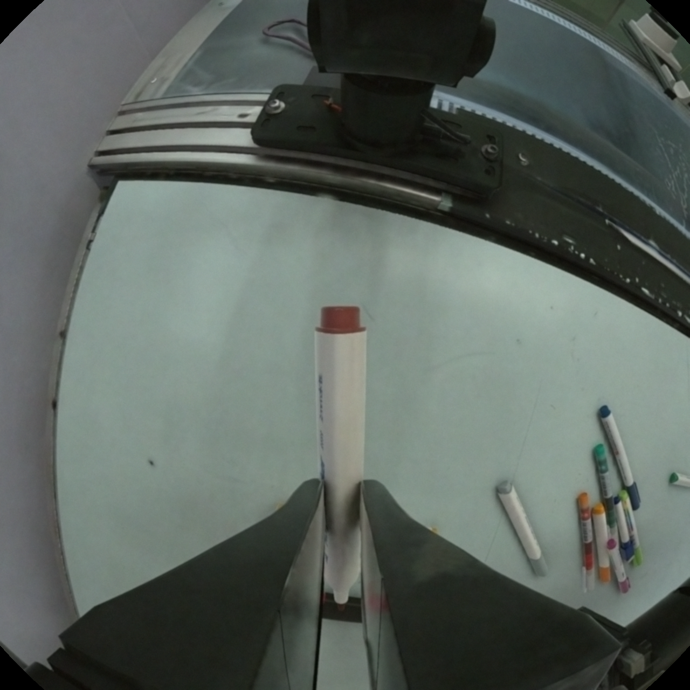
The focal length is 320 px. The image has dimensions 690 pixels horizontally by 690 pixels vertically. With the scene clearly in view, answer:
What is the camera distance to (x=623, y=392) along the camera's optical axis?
0.213m

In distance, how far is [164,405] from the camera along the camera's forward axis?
21.7 cm

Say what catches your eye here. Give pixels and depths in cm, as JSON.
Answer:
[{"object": "white pen", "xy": [346, 439], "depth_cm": 7.5}]

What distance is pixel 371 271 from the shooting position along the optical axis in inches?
8.72

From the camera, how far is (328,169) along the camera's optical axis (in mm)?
222

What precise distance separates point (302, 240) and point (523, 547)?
1.045ft

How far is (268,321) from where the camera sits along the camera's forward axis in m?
0.220

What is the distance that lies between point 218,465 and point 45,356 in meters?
0.265

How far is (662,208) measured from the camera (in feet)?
0.719

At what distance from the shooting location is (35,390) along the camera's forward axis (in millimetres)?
237

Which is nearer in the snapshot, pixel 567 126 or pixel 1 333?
pixel 1 333

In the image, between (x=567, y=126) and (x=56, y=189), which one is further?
(x=567, y=126)

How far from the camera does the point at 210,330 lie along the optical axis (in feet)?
0.722

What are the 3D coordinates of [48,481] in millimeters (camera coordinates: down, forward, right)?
(172, 245, -374)

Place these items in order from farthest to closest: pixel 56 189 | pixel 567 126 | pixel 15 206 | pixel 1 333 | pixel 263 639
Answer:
pixel 567 126 > pixel 56 189 > pixel 1 333 > pixel 15 206 > pixel 263 639

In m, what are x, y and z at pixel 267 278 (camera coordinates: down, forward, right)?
(-0.049, 0.222, -0.056)

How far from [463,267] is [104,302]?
0.305m

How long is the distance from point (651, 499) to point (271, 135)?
529 millimetres
